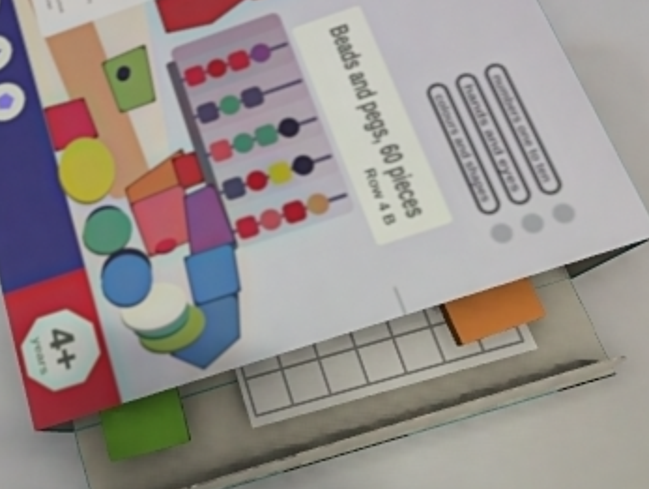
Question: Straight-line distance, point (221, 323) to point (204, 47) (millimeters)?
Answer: 82 millimeters

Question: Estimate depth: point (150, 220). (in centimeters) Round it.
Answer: 13 centimeters

